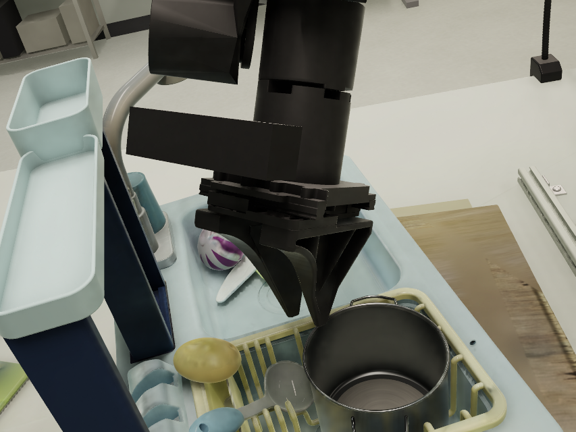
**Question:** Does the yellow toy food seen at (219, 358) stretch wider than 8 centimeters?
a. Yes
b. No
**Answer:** b. No

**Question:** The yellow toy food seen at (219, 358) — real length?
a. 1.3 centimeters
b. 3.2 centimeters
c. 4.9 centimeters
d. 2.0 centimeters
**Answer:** c. 4.9 centimeters

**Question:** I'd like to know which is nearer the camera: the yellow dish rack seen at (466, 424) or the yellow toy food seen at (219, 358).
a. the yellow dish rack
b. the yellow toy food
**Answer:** a. the yellow dish rack

